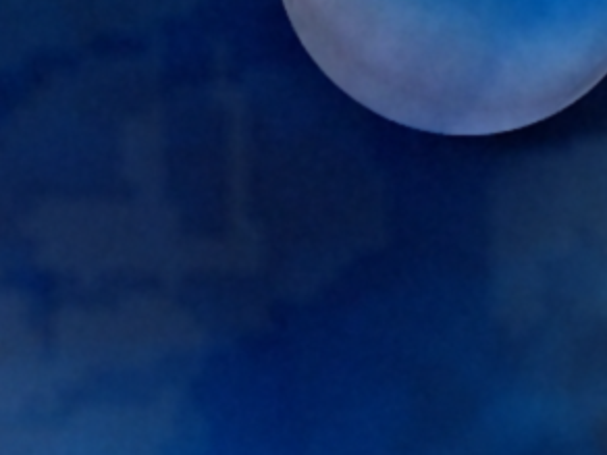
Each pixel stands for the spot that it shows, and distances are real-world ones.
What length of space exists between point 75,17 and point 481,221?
0.09 metres

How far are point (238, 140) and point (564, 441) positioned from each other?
89mm

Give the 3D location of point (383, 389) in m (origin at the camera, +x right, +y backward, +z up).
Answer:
(0.016, -0.276, -0.032)

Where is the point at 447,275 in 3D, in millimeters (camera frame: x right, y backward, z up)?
(29, -281, -10)

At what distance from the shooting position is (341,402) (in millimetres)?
275

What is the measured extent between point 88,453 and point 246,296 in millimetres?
43

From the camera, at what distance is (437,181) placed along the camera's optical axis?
0.28 meters

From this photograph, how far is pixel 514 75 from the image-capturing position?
221 millimetres

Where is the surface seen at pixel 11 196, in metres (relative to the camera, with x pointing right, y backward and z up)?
(-0.058, -0.278, 0.006)

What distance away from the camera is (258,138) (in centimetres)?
28.3

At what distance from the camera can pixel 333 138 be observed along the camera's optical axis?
284mm

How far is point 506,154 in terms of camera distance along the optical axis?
28.6cm

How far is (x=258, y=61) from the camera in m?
0.29

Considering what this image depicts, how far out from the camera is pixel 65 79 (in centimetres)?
28.3

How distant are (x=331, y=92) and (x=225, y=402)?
0.218ft

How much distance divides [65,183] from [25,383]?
0.04 m

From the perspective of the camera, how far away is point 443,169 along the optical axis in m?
0.28
